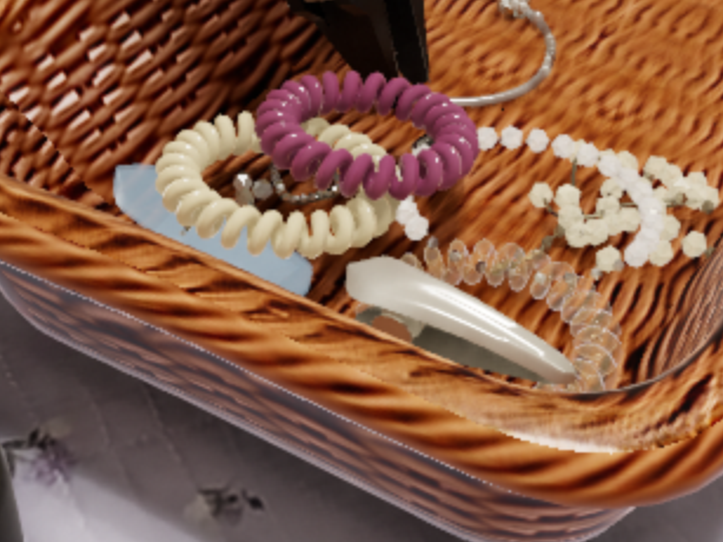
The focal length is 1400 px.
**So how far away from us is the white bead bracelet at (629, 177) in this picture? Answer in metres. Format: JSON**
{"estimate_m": 0.317}

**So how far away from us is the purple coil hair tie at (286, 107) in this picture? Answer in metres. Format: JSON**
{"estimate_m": 0.317}

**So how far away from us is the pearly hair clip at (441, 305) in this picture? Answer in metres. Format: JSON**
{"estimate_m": 0.274}

